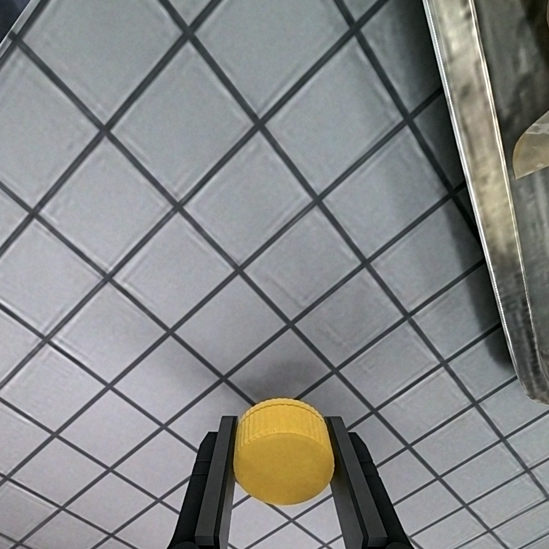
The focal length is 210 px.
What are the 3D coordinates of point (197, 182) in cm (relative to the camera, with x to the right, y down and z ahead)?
(-3.3, -3.9, 8.5)

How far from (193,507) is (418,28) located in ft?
0.60

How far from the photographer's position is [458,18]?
62mm

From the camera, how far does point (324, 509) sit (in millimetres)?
151

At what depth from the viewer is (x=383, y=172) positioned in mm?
91

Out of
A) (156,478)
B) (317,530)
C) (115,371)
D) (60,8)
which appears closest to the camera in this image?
(60,8)

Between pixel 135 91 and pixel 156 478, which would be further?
pixel 156 478

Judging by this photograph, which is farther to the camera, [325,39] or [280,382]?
[280,382]

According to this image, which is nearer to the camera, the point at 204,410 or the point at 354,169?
the point at 354,169

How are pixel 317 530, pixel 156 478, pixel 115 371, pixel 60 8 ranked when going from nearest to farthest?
pixel 60 8 → pixel 115 371 → pixel 156 478 → pixel 317 530

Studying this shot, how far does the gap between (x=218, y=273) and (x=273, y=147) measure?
2.32 inches

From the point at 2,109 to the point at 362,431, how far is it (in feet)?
0.75

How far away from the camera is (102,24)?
6.8cm

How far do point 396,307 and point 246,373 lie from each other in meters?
0.09

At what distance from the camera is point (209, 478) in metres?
0.07

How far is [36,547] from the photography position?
0.465 feet

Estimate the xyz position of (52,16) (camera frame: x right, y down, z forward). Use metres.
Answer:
(-0.078, -0.090, 0.066)

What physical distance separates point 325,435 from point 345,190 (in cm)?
9.9

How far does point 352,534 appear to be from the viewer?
6.8 cm

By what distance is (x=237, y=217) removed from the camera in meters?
0.09

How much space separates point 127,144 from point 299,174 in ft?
0.23

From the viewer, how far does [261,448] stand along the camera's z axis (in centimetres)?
7.8

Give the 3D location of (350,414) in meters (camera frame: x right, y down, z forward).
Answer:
(0.043, 0.081, 0.128)
